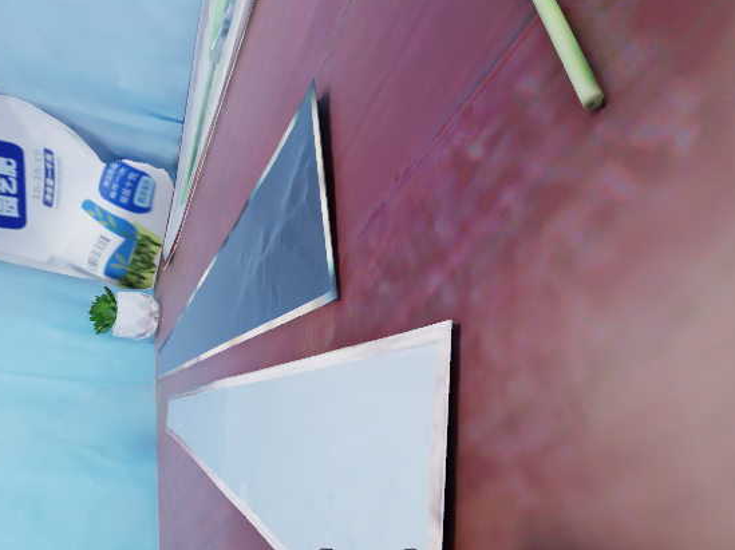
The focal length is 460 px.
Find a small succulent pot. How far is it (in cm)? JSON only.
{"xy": [122, 309], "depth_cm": 56.1}
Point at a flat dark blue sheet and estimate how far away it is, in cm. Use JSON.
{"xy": [252, 270], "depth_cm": 29.6}
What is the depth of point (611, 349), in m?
0.10
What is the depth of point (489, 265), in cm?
13.6
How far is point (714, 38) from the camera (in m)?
0.09
